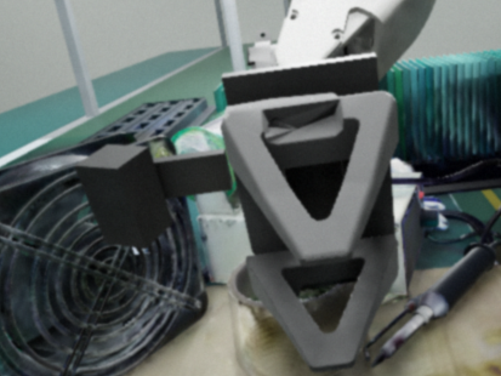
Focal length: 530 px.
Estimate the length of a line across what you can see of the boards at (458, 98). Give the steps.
True size ≈ 13.4 cm
Endpoints: (454, 56), (465, 154)
Size in pixels = √((465 − 454)² + (154 − 56)²) = 99 px
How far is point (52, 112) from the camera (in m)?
1.61
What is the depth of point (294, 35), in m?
0.31
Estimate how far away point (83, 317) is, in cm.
38.3
